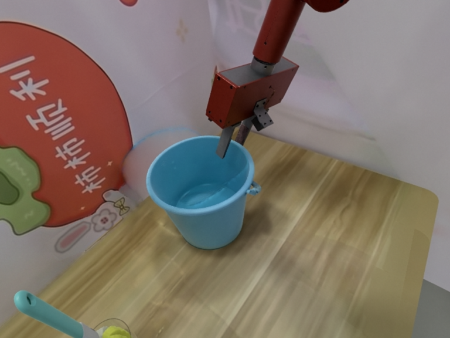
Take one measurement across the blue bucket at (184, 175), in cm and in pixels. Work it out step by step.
Real size ≈ 22.6 cm
Edges: (174, 143), (241, 227)
Apparent size = sqrt((241 - 174)^2 + (227 - 143)^2) = 107 px
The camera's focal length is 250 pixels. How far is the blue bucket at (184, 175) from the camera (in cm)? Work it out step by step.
Depth = focal length * real size / apparent size = 250 * 22.6 / 107 = 52.8 cm
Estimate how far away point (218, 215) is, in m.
0.43
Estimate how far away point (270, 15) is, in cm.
32.2
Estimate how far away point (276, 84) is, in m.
0.41
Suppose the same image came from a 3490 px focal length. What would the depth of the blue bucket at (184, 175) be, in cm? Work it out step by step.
Depth = focal length * real size / apparent size = 3490 * 22.6 / 107 = 737.1 cm
